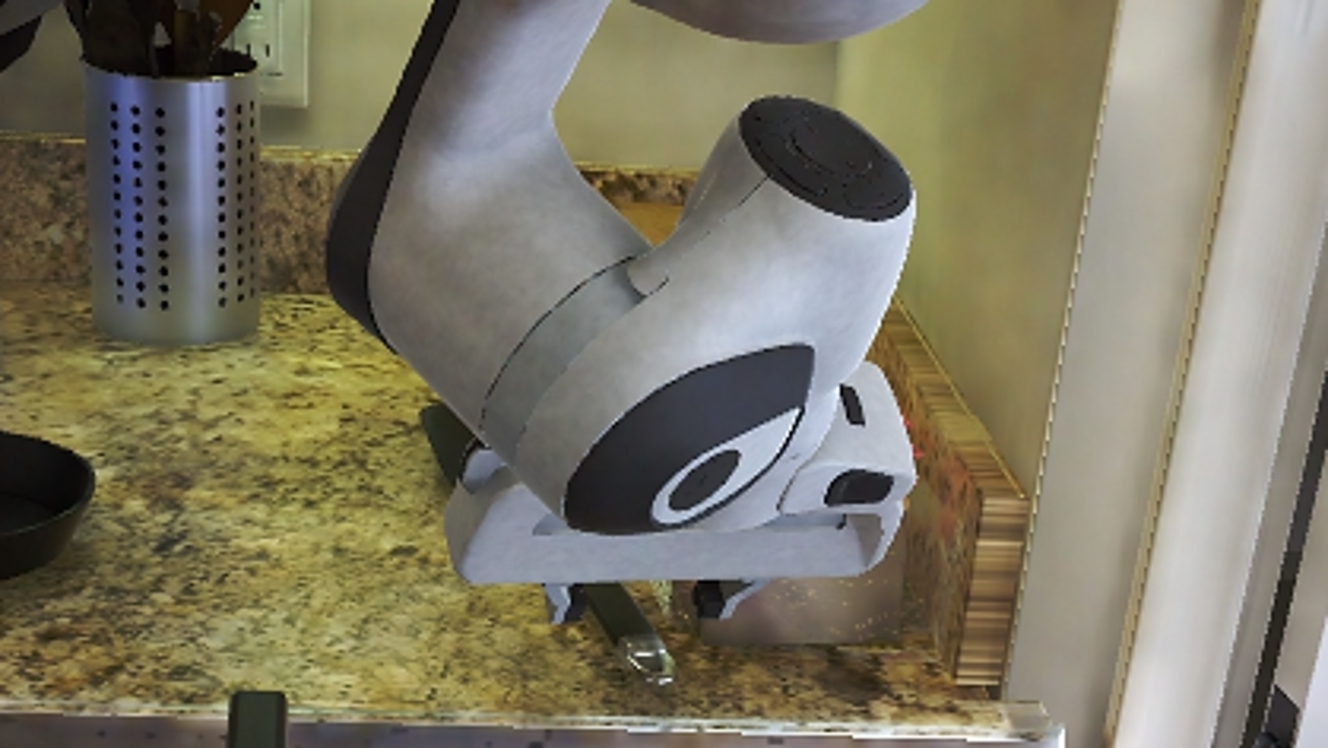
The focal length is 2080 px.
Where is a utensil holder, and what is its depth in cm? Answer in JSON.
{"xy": [204, 125], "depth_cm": 134.5}
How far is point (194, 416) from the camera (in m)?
1.288
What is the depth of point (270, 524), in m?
1.148
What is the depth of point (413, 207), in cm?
74.0
